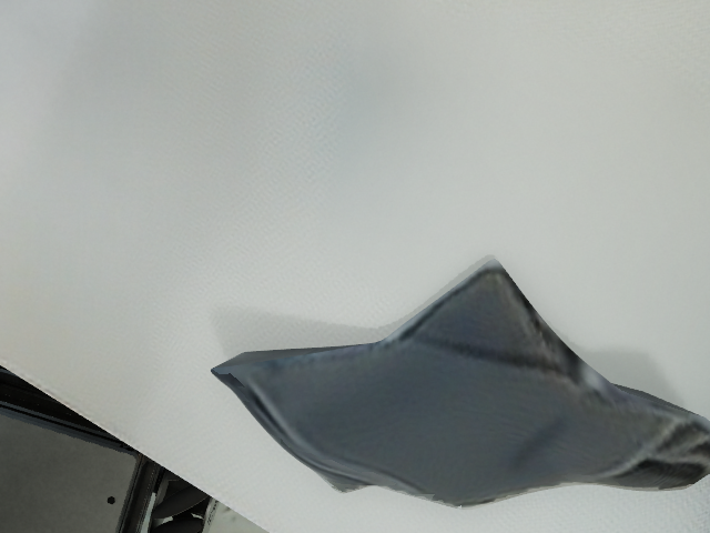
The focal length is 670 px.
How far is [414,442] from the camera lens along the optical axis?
0.812ft

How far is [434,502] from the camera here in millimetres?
268

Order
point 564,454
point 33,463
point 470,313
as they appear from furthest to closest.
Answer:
point 33,463 → point 470,313 → point 564,454

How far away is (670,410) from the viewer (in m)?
0.238

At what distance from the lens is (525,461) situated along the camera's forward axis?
0.813 feet

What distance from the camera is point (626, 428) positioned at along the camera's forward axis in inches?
9.30

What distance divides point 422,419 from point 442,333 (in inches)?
1.37

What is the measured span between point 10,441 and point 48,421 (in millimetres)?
47

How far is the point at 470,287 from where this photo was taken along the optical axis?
10.43 inches

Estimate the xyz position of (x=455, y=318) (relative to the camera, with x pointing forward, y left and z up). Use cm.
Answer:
(26.5, -4.0, -2.0)

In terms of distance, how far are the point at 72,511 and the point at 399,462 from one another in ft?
2.287

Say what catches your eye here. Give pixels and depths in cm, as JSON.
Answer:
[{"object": "dark grey cloth", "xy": [521, 421], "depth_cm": 24.5}]

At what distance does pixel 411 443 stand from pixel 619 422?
0.243 feet

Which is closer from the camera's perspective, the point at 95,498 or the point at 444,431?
the point at 444,431

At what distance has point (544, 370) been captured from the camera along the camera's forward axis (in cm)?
25.0

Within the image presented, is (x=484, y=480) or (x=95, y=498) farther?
(x=95, y=498)

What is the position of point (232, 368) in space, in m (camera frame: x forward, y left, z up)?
(0.237, 0.043, -0.036)

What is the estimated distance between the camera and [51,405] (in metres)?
0.934
